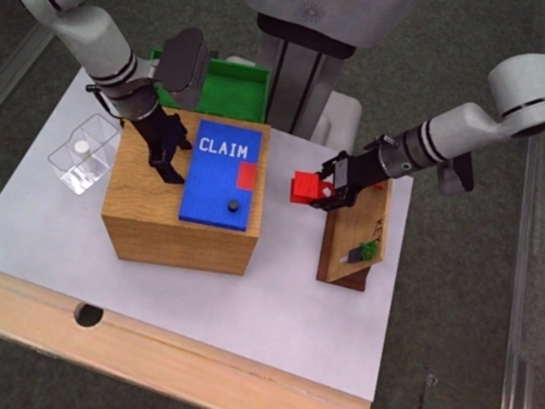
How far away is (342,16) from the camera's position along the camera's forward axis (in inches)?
27.64

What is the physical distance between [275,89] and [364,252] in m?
0.509

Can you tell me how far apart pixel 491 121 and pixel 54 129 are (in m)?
0.836

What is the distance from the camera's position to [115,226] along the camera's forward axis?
744 mm

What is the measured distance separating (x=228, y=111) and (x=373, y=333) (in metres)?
0.511

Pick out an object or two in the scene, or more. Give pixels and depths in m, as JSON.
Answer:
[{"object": "red block", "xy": [303, 181], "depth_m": 0.763}, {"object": "key", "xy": [353, 258], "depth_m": 0.843}, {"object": "folder", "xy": [230, 155], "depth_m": 0.764}]

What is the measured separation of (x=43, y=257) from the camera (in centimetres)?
88.0

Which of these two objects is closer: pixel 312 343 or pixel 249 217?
pixel 249 217

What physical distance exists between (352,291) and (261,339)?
0.681 ft

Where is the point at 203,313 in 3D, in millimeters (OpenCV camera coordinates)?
(-130, 203, 887)

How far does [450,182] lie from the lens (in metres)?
0.668

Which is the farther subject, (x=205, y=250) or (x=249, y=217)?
(x=205, y=250)

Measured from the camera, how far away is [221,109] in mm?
878

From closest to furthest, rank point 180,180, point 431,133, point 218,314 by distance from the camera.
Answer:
point 431,133
point 180,180
point 218,314

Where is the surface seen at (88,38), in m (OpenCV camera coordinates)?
(-0.190, -0.171, 0.490)

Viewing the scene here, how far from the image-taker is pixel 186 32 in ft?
1.854

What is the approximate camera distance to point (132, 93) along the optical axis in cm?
56.5

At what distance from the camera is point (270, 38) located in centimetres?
101.6
